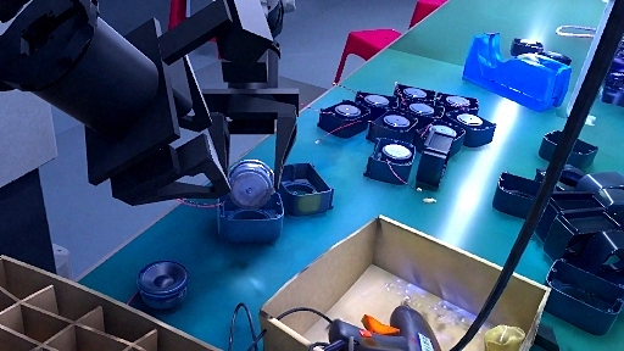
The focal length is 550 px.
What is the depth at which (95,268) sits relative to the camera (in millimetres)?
603

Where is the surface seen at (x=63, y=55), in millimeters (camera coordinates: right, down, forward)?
(-127, -62, 281)

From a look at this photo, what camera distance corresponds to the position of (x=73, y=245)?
1.76 meters

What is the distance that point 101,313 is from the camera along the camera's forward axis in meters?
0.50

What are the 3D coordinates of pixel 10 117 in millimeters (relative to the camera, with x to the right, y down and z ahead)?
(-412, -79, 750)

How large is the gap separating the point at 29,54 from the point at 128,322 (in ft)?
0.91

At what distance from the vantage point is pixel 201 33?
1.042 feet

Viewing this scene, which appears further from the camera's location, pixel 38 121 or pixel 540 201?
pixel 38 121

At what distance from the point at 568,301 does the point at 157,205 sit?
5.358ft

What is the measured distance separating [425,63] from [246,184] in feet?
2.90

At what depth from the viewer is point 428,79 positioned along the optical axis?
1.23 m

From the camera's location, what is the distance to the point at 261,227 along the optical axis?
0.66 m

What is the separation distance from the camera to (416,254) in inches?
23.98

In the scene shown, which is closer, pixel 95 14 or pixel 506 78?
pixel 95 14

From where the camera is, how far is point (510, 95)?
3.841ft

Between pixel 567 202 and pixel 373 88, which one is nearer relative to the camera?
pixel 567 202

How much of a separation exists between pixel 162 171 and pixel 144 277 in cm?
26.0

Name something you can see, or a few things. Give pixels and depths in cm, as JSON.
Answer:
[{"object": "speaker driver", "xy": [252, 194], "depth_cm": 56.3}, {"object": "blue tape dispenser", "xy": [525, 79], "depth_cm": 113.8}, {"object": "dark housing", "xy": [566, 274], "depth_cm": 64.4}, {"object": "black housing", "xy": [435, 159], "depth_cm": 79.0}]
